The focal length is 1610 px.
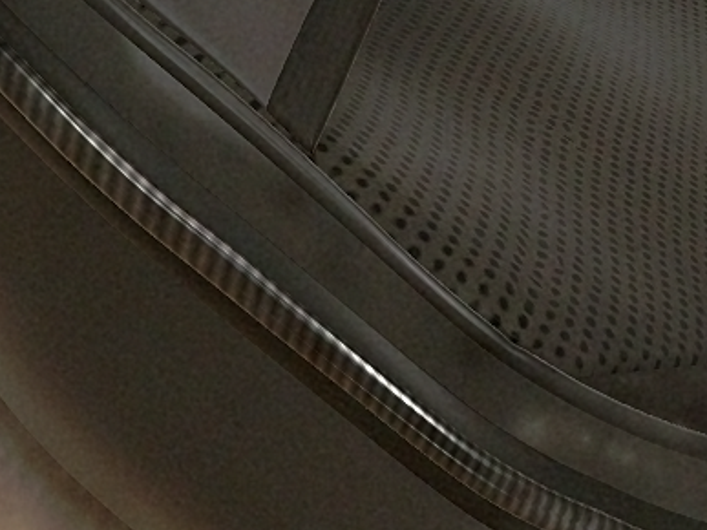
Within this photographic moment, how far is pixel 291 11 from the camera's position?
0.701ft

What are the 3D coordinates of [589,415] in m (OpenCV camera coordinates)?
(0.031, 0.020, 0.213)

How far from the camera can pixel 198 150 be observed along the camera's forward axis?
0.21 metres

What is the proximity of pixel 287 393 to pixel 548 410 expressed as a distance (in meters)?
0.03

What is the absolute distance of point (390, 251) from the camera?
204 mm

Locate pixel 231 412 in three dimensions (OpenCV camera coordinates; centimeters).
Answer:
(-1.6, 2.0, 21.7)

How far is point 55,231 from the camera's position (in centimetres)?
22.1

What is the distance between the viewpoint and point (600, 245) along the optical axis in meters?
0.24

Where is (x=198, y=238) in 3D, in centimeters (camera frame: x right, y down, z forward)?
(-2.0, -0.3, 20.7)

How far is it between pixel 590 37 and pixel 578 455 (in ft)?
0.40

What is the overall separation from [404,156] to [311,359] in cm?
3.3

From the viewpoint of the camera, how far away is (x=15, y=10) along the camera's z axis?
0.22 metres

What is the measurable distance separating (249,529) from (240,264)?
4.1 centimetres

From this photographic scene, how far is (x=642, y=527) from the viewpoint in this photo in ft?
0.72

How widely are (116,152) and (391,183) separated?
0.04 meters

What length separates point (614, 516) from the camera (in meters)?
0.22

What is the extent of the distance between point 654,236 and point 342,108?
0.06 m

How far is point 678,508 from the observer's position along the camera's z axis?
22.4 cm
